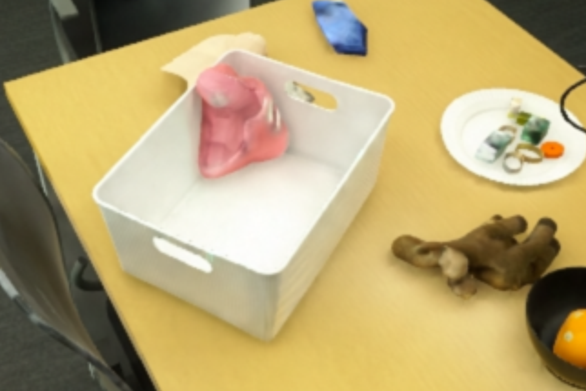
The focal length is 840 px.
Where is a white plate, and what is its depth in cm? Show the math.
Location: (468, 128)
Edge pixels: (442, 119), (585, 154)
Size in pixels = sqrt((585 - 442)**2 + (154 - 119)**2) = 147 px
Actual size ~ 22.2 cm
Depth = focal length * actual size / size in pixels = 840 * 22.2 / 147 = 126.9 cm
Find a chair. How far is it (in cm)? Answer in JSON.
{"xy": [11, 204], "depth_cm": 128.0}
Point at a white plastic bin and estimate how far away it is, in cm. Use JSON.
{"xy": [206, 235], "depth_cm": 126.6}
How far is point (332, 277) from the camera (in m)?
1.199
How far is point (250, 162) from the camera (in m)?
1.352
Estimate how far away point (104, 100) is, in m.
1.500
